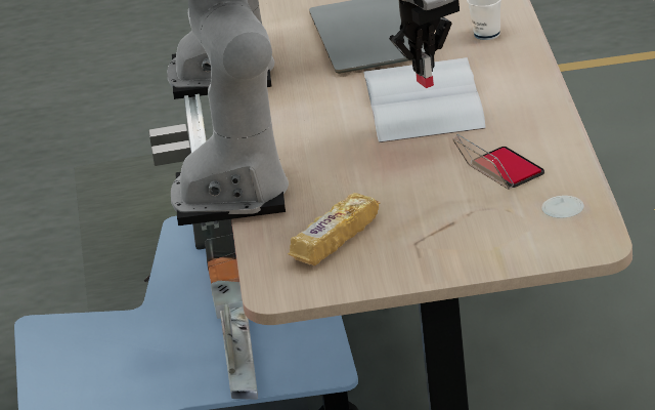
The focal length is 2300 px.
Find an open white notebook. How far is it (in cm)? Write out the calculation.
Position in the image: (437, 107)
Edges: (371, 107), (477, 92)
Span in the image = sqrt((477 - 371)^2 + (107 - 92)^2) = 107 px
Actual span ≈ 21.5 cm
Depth = focal length * actual span / span in the image = 2300 * 21.5 / 107 = 462.1 cm
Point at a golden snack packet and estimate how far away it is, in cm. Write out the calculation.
Position in the image: (334, 220)
Edges: (323, 215), (344, 242)
Span in the image = sqrt((344 - 323)^2 + (242 - 215)^2) = 34 px
Actual span ≈ 6.4 cm
Depth = focal length * actual span / span in the image = 2300 * 6.4 / 34 = 432.9 cm
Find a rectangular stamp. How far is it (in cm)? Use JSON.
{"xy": [426, 79], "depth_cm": 447.8}
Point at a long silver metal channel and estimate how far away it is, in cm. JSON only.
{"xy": [243, 363], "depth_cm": 476.2}
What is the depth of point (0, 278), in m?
5.532
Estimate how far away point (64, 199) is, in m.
5.820
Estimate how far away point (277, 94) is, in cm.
469.7
